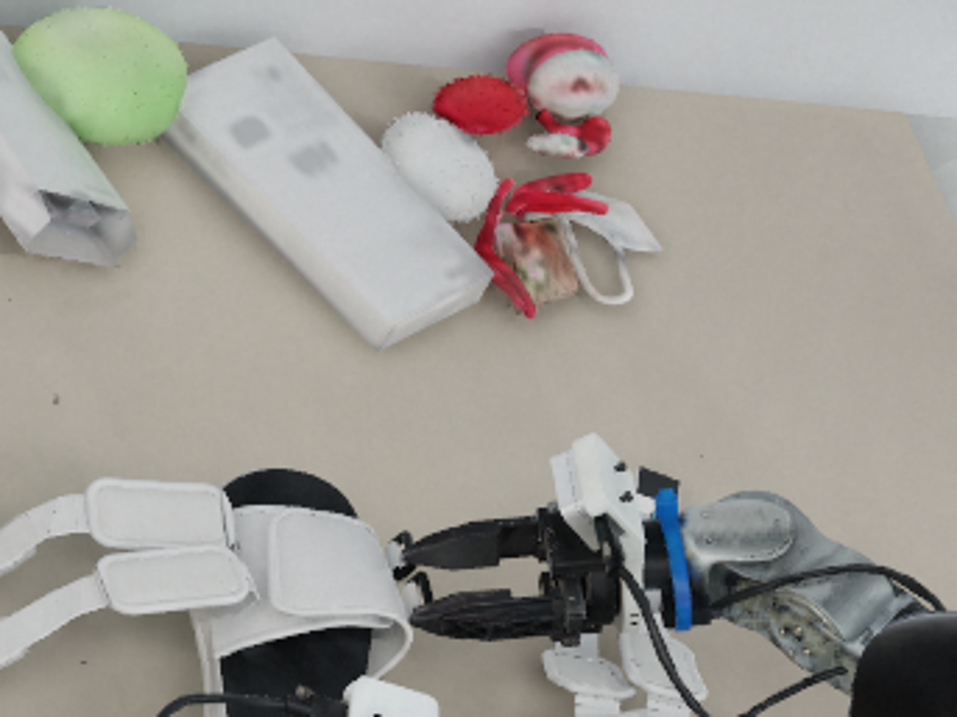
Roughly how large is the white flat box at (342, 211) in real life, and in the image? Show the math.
Physical size ≈ 19.6 cm
Edge pixels: (201, 69), (446, 315)
Apparent size = √((446 − 201)² + (315 − 69)²) = 347 px
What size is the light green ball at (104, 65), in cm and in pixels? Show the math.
Physical size ≈ 8.6 cm
Edge pixels: (56, 14), (164, 129)
Apparent size = √((164 − 56)² + (129 − 14)²) = 158 px
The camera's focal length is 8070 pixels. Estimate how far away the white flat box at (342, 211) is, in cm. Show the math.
Distance = focal length × physical size ÷ apparent size = 8070 × 19.6 ÷ 347 = 455.8 cm
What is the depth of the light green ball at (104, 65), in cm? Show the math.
Distance = focal length × physical size ÷ apparent size = 8070 × 8.6 ÷ 158 = 439.3 cm
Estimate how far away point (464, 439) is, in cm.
440.9
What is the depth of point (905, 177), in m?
4.749
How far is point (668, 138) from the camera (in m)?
4.669
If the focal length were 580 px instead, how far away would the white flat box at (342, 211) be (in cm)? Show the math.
Distance = focal length × physical size ÷ apparent size = 580 × 19.6 ÷ 347 = 32.8 cm
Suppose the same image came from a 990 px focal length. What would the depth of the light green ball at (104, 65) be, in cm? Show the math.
Distance = focal length × physical size ÷ apparent size = 990 × 8.6 ÷ 158 = 53.9 cm
